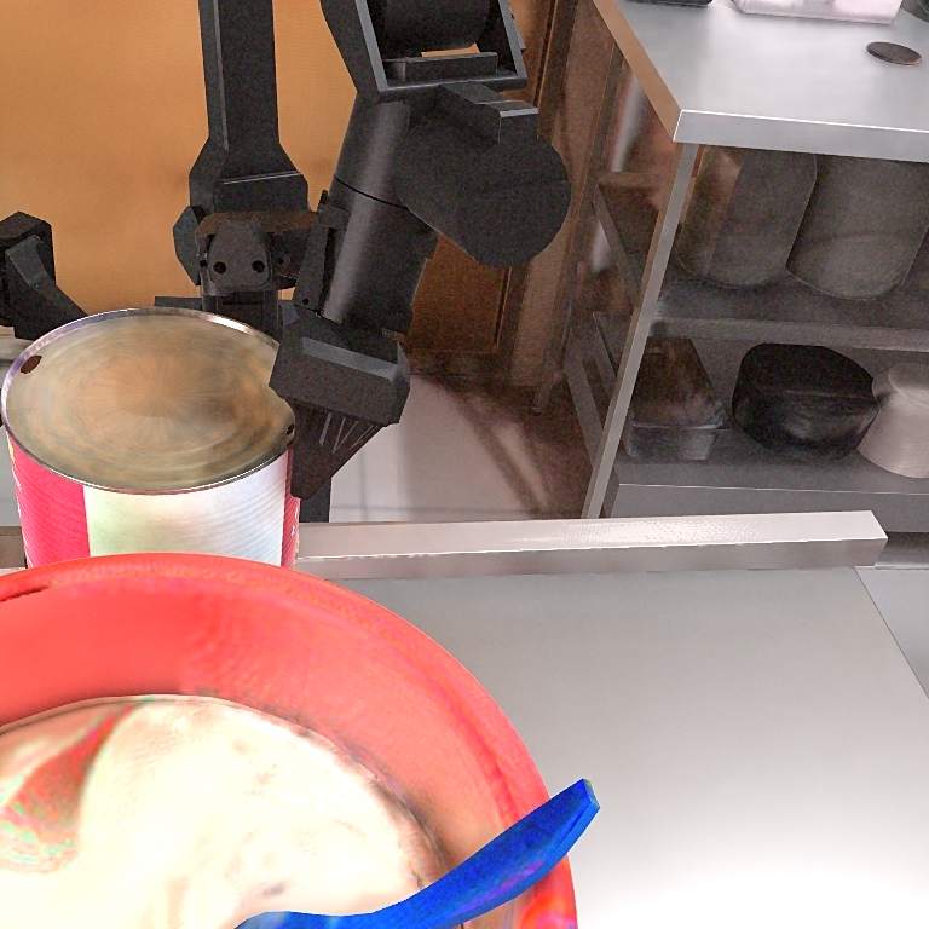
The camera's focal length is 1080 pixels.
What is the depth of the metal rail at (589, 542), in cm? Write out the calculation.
True size ≈ 3.6 cm
Edges: (589, 519), (591, 573)
Apparent size = √((591 - 589)² + (573 - 519)²) = 54 px
Distance from the camera = focal length · true size / apparent size = 1080 · 3.6 / 54 = 72.0 cm
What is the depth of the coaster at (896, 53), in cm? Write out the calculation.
True size ≈ 7.6 cm
Edges: (866, 46), (921, 60)
Apparent size = √((921 - 866)² + (60 - 46)²) = 57 px
Distance from the camera = focal length · true size / apparent size = 1080 · 7.6 / 57 = 144.0 cm
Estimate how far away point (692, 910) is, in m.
0.54
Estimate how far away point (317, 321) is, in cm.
50.4
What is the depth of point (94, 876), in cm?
47.9
